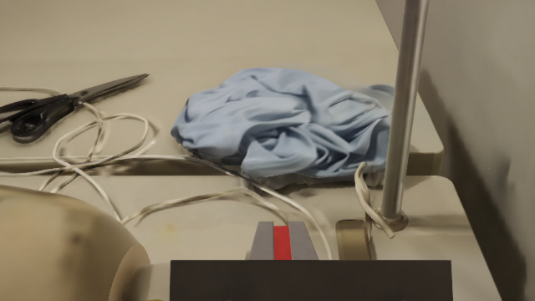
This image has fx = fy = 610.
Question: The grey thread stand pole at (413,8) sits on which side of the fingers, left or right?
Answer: right

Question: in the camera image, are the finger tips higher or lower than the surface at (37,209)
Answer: lower

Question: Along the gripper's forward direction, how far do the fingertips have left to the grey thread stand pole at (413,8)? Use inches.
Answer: 10.4

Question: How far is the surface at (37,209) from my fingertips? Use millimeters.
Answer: 77

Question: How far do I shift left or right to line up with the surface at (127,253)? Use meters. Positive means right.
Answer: -0.052

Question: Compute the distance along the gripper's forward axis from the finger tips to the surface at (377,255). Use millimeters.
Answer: 294

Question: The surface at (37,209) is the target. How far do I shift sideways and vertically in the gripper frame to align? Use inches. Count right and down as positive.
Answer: [-3.0, -0.5]

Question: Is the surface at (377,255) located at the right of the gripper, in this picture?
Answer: yes

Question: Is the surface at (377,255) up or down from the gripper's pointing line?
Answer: down

